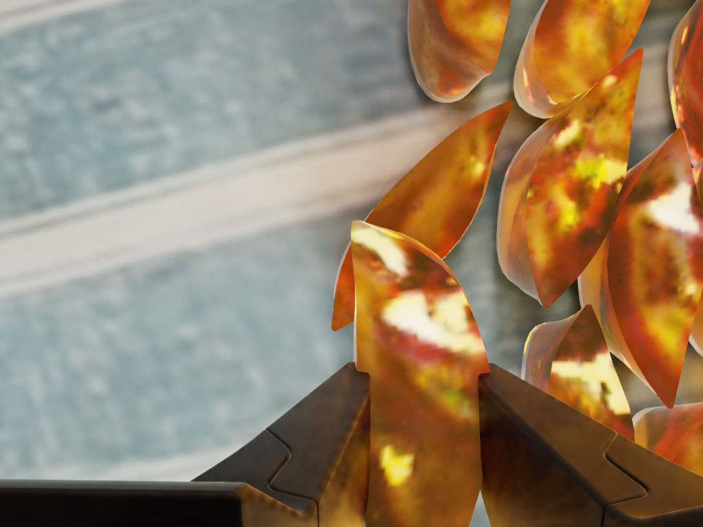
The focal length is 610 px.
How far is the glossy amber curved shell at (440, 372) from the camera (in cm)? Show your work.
True size: about 2.0 cm
Opposite edges: (369, 374), (490, 371)
Apparent size = sqrt((490 - 369)^2 + (374 - 371)^2) = 121 px
Depth = focal length * true size / apparent size = 610 * 2.0 / 121 = 10.1 cm
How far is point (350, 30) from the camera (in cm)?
17.3
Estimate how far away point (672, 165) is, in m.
0.138
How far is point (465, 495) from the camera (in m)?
0.096
